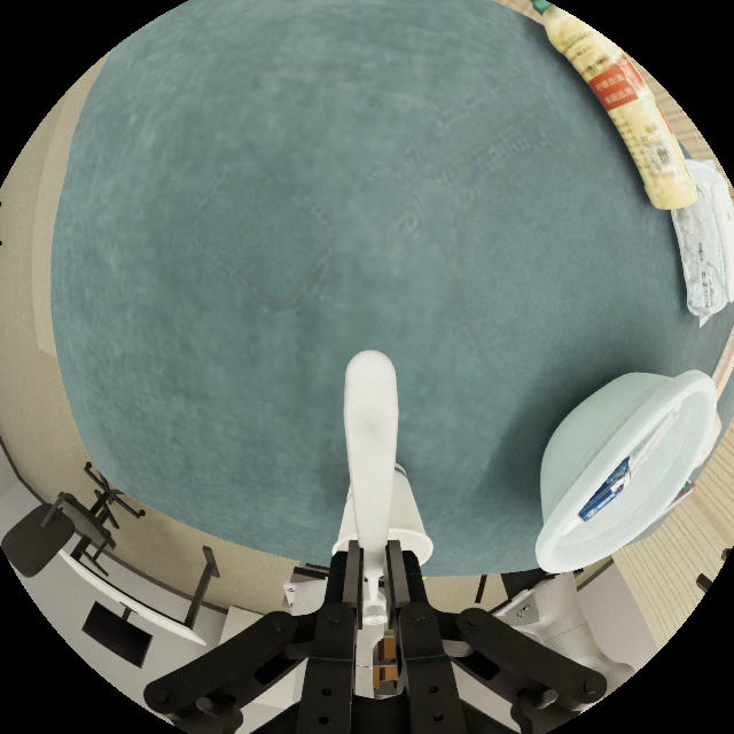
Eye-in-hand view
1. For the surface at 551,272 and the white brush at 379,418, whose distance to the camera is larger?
the surface at 551,272
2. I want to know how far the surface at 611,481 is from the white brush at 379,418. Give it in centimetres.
29.9 centimetres
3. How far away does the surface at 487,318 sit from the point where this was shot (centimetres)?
19.6 centimetres
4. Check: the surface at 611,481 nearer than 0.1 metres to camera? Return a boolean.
false
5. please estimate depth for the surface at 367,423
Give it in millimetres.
78 millimetres
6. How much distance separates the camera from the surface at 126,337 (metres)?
0.200 metres
